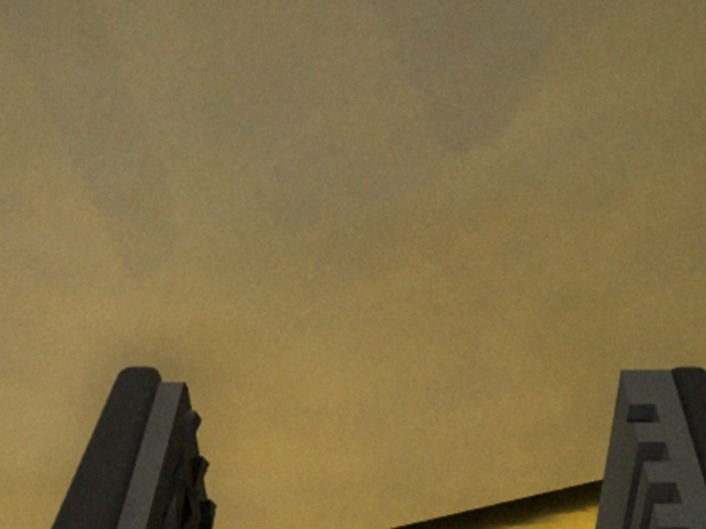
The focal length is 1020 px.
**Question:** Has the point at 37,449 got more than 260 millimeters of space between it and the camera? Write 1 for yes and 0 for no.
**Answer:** 0

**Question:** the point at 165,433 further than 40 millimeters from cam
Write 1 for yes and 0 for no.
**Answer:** 1

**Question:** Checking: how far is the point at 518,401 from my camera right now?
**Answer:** 125 millimeters

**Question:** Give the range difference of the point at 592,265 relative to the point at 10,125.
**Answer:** 30 millimeters

